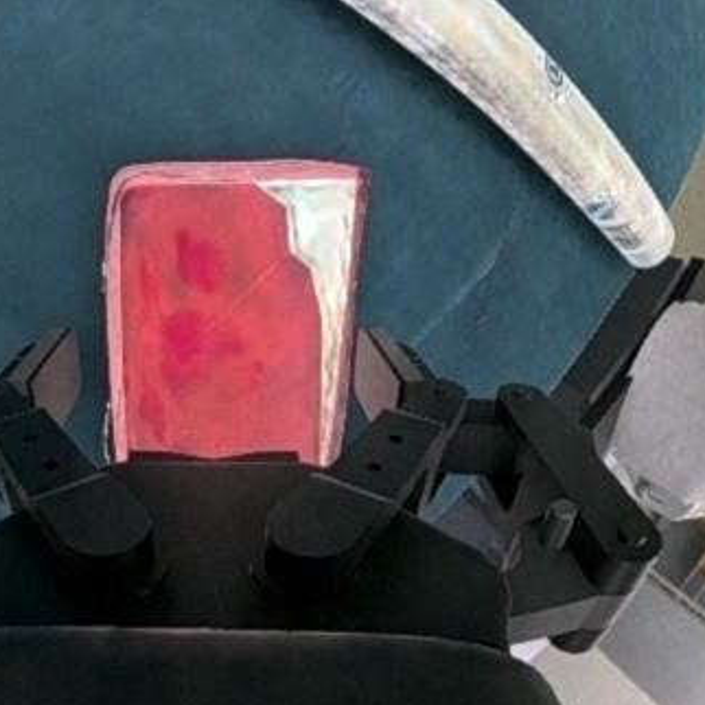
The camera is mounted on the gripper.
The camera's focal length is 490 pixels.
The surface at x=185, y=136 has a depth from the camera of 14.1 cm.
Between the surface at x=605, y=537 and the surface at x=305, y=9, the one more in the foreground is the surface at x=605, y=537.
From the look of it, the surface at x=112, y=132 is 12.9 cm from the camera.
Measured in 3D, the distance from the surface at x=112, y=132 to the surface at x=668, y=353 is 35.9 cm.
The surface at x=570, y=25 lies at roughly 19.9 cm from the camera.
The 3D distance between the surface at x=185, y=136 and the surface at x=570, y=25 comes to 20.5 cm.
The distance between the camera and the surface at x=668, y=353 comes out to 30.8 cm.
